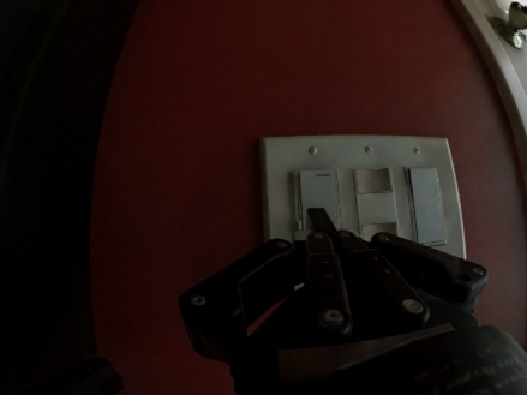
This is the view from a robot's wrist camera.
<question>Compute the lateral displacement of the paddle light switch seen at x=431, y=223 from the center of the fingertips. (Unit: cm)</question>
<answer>10.0 cm to the right, roughly.</answer>
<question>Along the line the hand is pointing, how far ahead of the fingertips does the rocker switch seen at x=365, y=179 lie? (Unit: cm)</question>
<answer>3.3 cm forward.</answer>
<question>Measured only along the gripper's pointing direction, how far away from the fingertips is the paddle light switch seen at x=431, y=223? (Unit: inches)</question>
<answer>Roughly 0.4 in.</answer>
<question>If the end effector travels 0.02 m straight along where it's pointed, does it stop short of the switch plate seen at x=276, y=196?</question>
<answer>yes</answer>
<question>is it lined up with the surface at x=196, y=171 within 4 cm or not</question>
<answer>no</answer>
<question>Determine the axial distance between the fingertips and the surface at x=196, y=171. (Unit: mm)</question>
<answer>It's 50 mm.</answer>
